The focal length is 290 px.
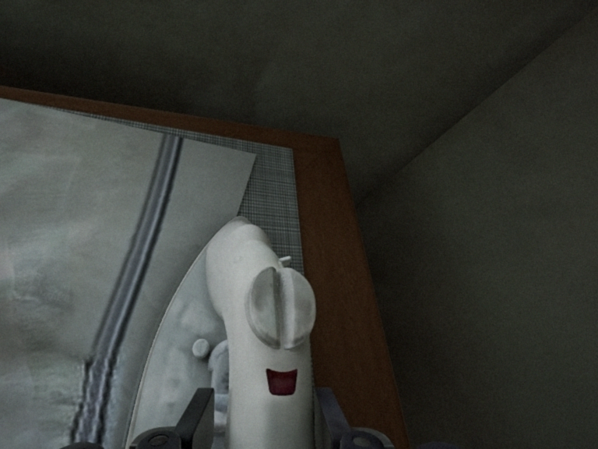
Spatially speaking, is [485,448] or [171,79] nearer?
[171,79]

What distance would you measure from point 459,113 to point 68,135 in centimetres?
48.7

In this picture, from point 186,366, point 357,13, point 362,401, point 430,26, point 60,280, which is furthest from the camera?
point 430,26

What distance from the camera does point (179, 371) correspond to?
0.525 feet

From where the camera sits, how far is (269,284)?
0.114 meters

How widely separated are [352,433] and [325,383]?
0.556ft

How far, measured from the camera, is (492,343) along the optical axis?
1.326 feet

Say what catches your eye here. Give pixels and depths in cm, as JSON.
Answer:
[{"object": "woven mat", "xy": [270, 166], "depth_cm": 30.5}]

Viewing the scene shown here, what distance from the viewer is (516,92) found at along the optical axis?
395 millimetres

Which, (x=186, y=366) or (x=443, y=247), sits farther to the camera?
(x=443, y=247)

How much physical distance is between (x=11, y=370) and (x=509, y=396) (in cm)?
49.6

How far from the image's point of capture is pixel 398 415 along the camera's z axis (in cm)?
25.5

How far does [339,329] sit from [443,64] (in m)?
0.328

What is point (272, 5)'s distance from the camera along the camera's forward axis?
270 mm

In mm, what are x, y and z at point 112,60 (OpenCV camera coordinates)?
(-199, -174, 288)

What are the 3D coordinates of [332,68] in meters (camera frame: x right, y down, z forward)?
(0.036, -0.181, 0.344)

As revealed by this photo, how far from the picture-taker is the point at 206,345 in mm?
159

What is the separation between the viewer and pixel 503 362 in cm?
39.1
